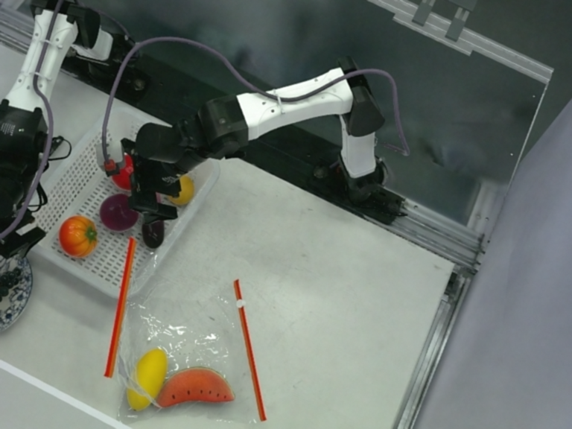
Distance from the orange red fake food at column 80, row 232 to the watermelon slice fake food at column 189, row 390, in metres? 0.36 m
Quick one: depth of the spot at pixel column 31, row 8, in metres? 1.31 m
which is nearer, the spot at pixel column 315, row 156 or the clear zip top bag at column 132, row 333 The clear zip top bag at column 132, row 333
